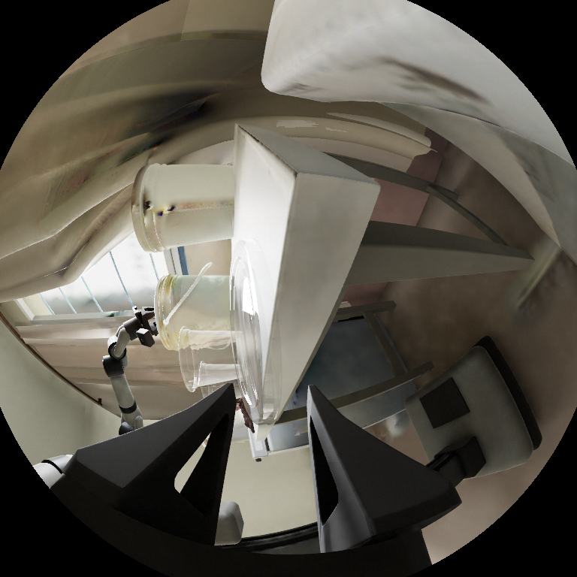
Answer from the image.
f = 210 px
Q: Camera-to-point x=345, y=365 range? Answer in a sentence.
A: The depth is 37.6 inches.
Q: Point x=313, y=460 or the clear plastic lid at x=252, y=357, farther from camera? Answer in a sentence.
A: I think the clear plastic lid at x=252, y=357.
Q: Order point x=356, y=405 and the white lidded bucket at x=195, y=218 by distance to the camera: which is closest? Answer in a sentence.
A: It looks like the white lidded bucket at x=195, y=218 is nearer.
Q: What's the difference between how far point x=484, y=306 is and how far point x=184, y=290 is from the camera? Tell me briefly.
A: 5.0 inches.
